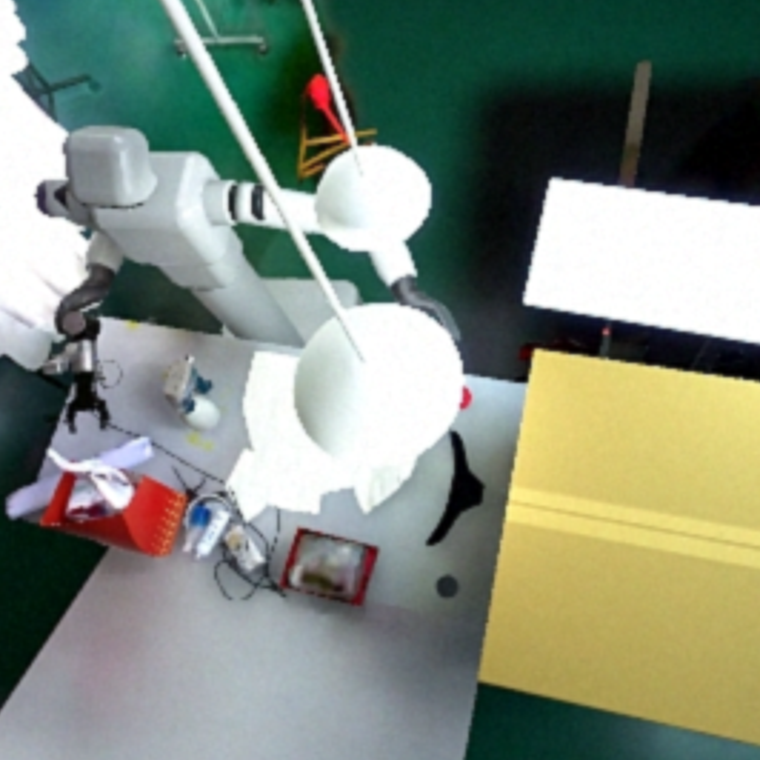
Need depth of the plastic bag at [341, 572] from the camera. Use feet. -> 5.8 ft.
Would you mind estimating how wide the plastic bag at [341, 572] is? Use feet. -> 0.6 ft.
